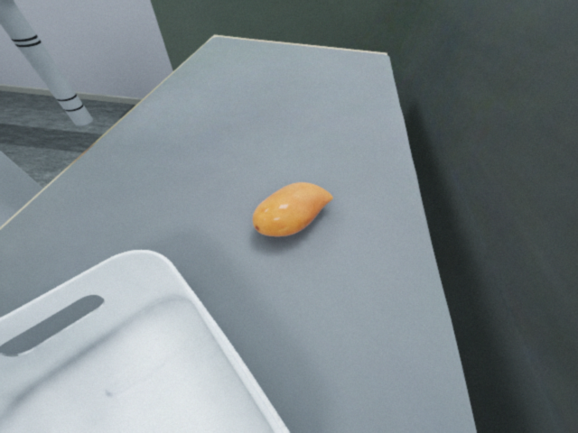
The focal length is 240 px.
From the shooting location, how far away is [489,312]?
0.482m

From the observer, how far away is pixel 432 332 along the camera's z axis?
268 mm

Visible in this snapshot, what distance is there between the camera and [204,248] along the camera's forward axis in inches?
12.58

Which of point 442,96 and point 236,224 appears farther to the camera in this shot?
point 442,96

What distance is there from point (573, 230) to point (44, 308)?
0.640 metres

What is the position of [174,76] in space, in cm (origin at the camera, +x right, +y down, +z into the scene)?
(-29.9, -36.8, 61.8)

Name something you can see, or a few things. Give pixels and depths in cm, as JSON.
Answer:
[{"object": "orange mango", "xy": [283, 215], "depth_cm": 29.3}]

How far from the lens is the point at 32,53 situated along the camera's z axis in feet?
2.139

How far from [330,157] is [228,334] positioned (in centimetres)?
33.9

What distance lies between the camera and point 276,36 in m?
1.073

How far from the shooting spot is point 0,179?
630 mm

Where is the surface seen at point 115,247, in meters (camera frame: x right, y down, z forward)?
(-0.232, 0.042, 0.315)

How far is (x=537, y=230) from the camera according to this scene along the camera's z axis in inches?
15.81

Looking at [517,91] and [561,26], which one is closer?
[561,26]

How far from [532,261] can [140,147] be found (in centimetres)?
72.6

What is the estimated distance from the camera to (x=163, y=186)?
0.384 metres

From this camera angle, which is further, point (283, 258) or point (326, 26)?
point (326, 26)

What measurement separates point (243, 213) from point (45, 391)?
26.9 cm
